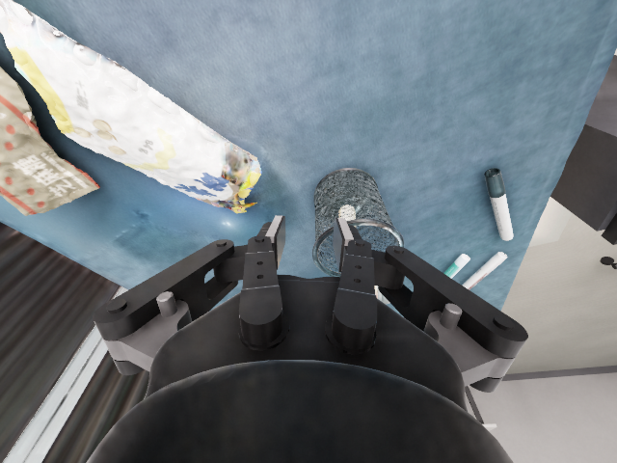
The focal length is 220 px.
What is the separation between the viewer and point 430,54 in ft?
0.61

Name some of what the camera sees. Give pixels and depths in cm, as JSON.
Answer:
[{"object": "black capped marker", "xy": [504, 219], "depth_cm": 29.9}, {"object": "black mesh pen holder", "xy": [343, 186], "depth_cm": 23.4}]

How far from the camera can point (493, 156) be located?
25.2 cm

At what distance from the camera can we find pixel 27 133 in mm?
205

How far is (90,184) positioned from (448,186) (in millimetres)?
438

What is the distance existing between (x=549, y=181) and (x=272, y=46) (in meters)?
0.35

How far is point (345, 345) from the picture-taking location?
0.06m

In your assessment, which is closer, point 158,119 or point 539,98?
point 158,119

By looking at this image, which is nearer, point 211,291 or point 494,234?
point 211,291

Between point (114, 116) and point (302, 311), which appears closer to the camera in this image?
point (302, 311)

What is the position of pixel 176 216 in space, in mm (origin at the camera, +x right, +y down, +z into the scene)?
(-190, -22, 310)

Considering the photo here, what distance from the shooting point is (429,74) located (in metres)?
0.20

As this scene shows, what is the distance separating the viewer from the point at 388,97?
0.686ft

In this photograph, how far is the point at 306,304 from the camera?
2.97 inches

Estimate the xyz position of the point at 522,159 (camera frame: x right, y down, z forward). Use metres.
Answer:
(0.242, -0.082, 0.255)

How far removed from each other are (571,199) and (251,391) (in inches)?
21.81

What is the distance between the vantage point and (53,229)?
1.065 feet
